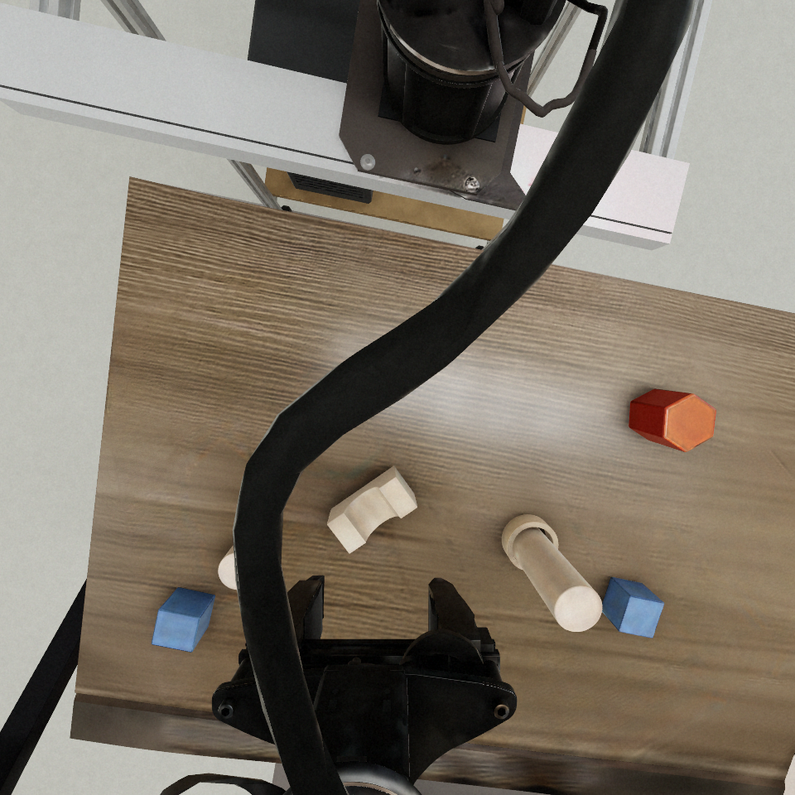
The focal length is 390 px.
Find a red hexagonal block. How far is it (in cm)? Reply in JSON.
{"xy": [667, 421], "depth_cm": 27.3}
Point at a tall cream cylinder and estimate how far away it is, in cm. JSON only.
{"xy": [562, 597], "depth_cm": 23.1}
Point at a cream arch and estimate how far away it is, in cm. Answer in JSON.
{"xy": [402, 502], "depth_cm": 28.3}
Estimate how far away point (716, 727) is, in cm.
35.0
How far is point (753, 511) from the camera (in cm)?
32.8
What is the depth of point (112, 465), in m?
0.30
